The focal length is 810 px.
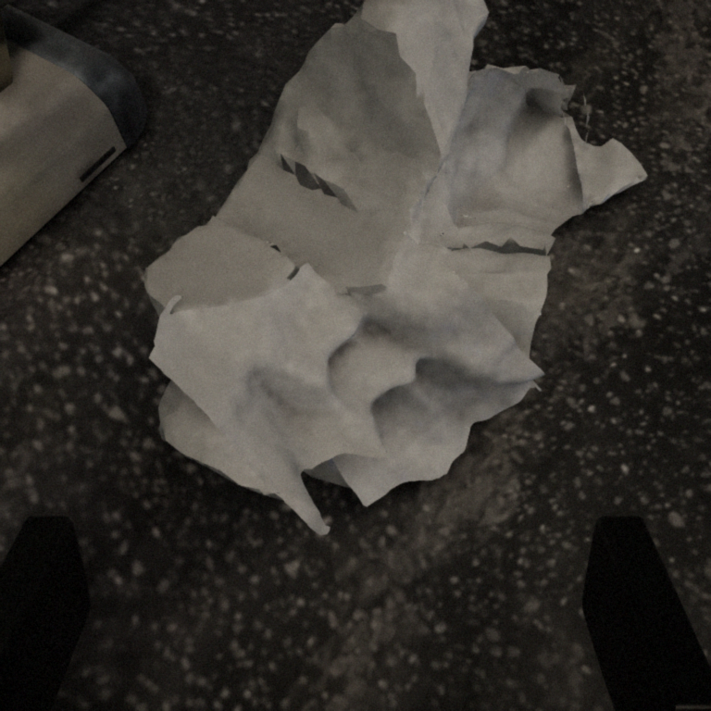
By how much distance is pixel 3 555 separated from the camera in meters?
0.19

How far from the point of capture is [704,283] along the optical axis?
234 millimetres

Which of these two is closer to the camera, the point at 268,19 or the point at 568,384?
the point at 568,384

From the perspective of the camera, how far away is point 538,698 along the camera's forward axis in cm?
17.7

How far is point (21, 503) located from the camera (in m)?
0.19

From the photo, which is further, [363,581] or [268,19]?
[268,19]

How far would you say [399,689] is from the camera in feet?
0.58

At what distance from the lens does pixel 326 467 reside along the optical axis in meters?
0.19

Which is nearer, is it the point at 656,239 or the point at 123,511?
the point at 123,511

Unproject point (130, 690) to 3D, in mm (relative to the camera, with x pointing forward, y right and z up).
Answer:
(174, -48, -72)

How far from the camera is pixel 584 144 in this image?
0.25m

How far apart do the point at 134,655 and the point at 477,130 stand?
0.543ft

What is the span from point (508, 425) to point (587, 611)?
0.252 feet

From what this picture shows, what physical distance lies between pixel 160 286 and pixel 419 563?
0.288 ft

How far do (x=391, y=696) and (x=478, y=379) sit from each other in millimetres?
72

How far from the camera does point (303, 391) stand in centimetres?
15.5

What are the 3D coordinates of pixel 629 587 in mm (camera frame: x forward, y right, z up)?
(116, 39, -33)
